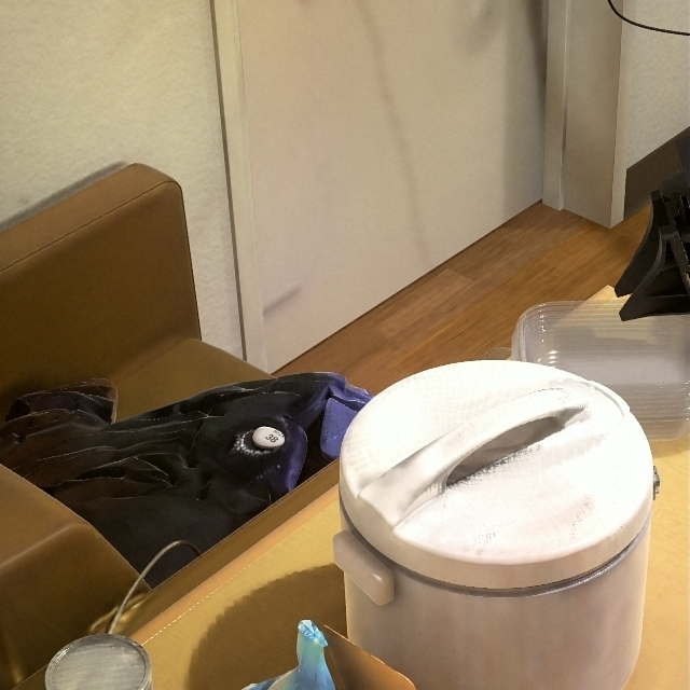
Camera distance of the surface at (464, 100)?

It's 10.9 ft away.

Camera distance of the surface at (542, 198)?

About 12.0 ft from the camera.

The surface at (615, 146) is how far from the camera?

11.3 ft.

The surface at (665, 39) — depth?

Looks like 11.3 ft.

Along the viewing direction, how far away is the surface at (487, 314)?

Roughly 11.0 ft from the viewpoint.

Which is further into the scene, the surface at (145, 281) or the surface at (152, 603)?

The surface at (145, 281) is further away.

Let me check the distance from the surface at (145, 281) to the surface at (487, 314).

That's roughly 3.3 ft.

